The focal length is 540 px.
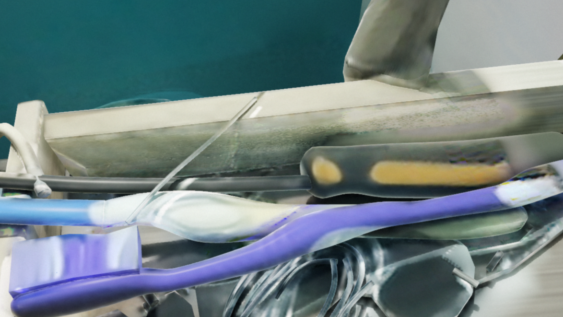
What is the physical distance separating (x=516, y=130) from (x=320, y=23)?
0.541m

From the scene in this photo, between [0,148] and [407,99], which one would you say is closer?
[407,99]

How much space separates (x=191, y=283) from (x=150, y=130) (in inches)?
1.95

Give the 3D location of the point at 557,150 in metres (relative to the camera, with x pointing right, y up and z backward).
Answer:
(0.083, 0.002, -0.164)

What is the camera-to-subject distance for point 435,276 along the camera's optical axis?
5.66 inches

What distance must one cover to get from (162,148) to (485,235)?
3.75 inches

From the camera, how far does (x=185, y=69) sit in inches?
28.29

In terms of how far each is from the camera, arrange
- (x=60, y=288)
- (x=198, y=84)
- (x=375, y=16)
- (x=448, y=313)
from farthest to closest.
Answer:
(x=198, y=84), (x=375, y=16), (x=448, y=313), (x=60, y=288)

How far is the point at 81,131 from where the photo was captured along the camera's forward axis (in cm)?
14.9

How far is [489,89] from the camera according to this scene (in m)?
0.163

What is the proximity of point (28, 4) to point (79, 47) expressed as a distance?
0.075 m

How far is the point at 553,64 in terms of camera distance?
17.2 cm

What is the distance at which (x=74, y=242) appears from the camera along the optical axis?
12.0cm

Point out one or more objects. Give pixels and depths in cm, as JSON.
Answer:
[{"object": "purple toothbrush", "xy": [72, 285], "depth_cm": 11.4}]

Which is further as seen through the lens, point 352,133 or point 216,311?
point 352,133

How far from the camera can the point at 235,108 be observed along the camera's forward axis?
15.6cm

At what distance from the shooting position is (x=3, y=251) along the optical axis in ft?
0.412

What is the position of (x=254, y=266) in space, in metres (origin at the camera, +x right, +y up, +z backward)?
(-0.006, -0.025, -0.125)
